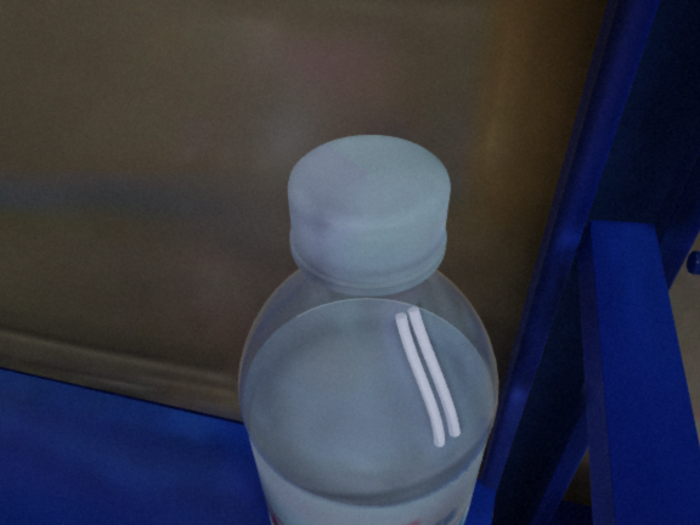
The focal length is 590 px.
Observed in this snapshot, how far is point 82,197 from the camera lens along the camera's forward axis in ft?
0.82

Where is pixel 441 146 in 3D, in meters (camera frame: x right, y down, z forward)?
(0.030, -0.038, 0.195)

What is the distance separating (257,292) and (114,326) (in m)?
0.10

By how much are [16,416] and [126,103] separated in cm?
22.0

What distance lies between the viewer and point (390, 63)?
0.18 meters

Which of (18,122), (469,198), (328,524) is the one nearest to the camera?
(328,524)

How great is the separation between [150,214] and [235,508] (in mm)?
153

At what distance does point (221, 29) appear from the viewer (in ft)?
0.60

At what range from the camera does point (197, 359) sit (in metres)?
0.31

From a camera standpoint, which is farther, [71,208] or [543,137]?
[71,208]

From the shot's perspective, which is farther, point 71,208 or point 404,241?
point 71,208

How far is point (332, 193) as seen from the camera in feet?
0.37

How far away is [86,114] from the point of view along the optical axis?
219mm

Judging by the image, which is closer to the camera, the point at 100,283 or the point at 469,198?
the point at 469,198

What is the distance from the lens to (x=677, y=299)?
0.765ft

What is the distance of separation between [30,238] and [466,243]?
207 mm

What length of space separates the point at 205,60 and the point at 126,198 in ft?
0.27

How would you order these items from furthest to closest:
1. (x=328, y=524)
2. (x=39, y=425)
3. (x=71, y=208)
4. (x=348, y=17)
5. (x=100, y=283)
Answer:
(x=39, y=425), (x=100, y=283), (x=71, y=208), (x=348, y=17), (x=328, y=524)

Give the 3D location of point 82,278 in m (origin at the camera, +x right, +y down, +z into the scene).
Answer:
(-0.136, 0.008, 0.292)

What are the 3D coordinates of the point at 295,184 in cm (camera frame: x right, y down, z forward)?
(-1.1, -1.5, 11.4)

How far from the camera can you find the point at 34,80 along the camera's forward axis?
0.700 feet

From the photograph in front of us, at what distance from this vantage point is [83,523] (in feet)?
0.94

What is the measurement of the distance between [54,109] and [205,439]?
18.8cm
